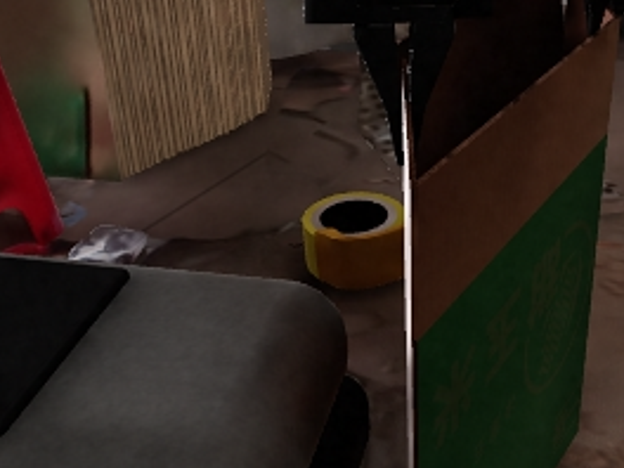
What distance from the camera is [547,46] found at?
69.4 cm

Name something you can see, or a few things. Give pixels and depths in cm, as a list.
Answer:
- yellow tape dispenser (343, 247): 91.6 cm

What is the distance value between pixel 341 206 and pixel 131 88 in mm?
326

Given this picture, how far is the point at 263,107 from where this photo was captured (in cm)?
133.8

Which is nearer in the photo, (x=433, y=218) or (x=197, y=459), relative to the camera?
(x=433, y=218)

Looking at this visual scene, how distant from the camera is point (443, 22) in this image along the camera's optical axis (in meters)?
0.434

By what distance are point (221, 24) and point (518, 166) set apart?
0.820m

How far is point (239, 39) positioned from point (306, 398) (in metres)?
0.813

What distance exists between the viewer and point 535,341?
568 mm

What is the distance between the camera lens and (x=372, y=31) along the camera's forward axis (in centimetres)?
43.8

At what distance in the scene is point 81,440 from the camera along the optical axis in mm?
483

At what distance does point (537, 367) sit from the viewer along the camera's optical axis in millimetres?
586

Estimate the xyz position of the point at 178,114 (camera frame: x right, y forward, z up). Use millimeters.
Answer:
(-169, 1218, 153)

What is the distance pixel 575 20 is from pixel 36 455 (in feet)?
1.519

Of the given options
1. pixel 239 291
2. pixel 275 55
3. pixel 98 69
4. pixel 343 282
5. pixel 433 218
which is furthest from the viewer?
pixel 275 55

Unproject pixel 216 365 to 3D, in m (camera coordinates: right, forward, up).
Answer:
(-0.052, 0.526, -0.072)

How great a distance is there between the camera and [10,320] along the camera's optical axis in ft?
1.855

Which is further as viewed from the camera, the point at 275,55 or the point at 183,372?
the point at 275,55
